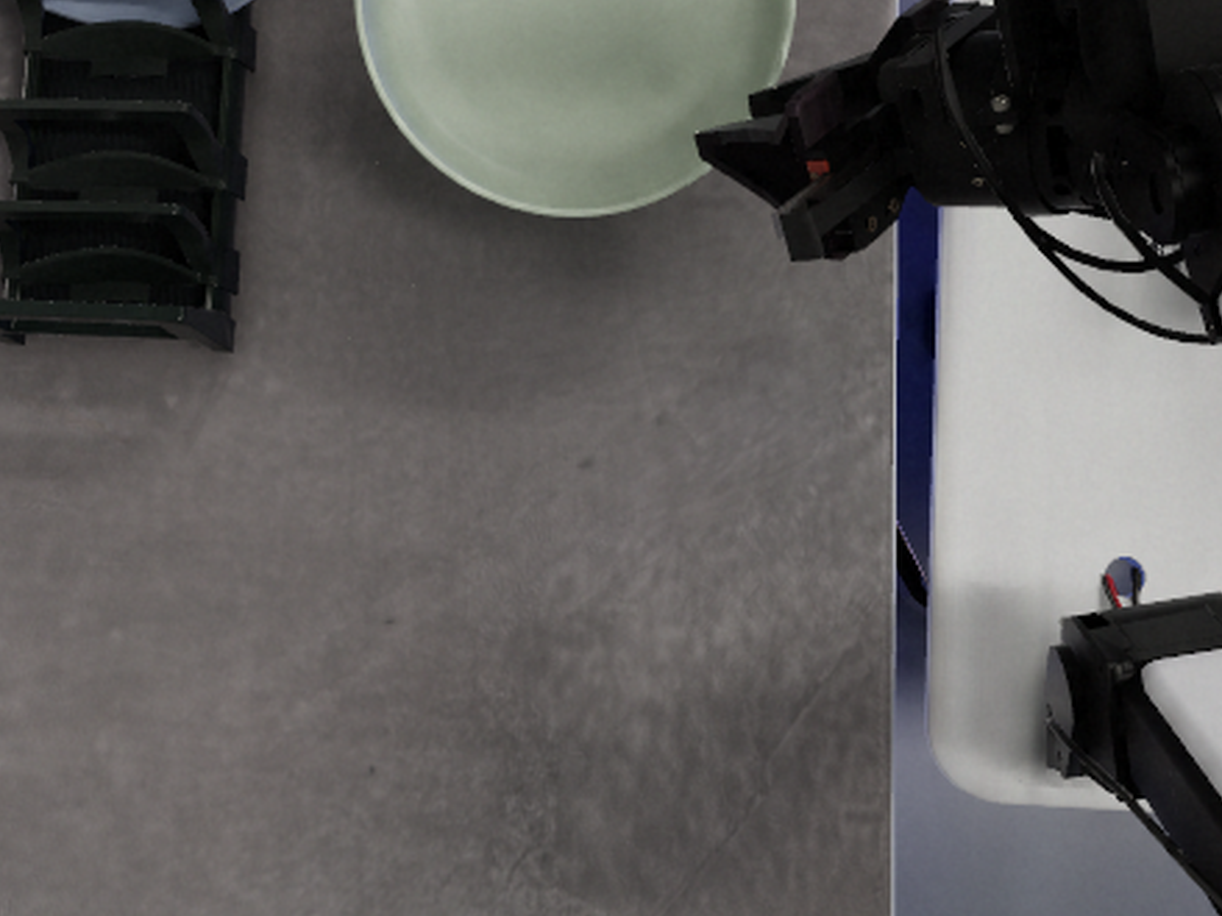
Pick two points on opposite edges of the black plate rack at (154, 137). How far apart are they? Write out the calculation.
True size ≈ 11.6 cm
Opposite edges: (8, 147), (247, 165)
Apparent size = √((247 − 8)² + (165 − 147)²) = 240 px
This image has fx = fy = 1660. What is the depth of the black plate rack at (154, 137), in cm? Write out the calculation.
Distance = focal length × true size ÷ apparent size = 1660 × 11.6 ÷ 240 = 80.2 cm
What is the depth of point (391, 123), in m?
0.851
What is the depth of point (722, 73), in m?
0.762
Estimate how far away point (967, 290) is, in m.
0.824
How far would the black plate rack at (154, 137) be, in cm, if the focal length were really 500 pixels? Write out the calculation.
Distance = focal length × true size ÷ apparent size = 500 × 11.6 ÷ 240 = 24.2 cm
